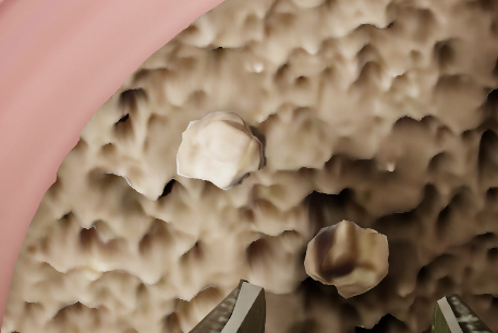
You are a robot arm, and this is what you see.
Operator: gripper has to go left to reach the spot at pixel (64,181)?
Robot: Yes.
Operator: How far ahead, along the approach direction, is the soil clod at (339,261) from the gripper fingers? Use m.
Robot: 0.016 metres.
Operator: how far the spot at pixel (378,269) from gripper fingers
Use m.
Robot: 0.026 metres.
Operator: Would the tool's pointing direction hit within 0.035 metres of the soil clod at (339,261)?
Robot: Yes.
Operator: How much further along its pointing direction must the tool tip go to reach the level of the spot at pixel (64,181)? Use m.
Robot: 0.040 metres.
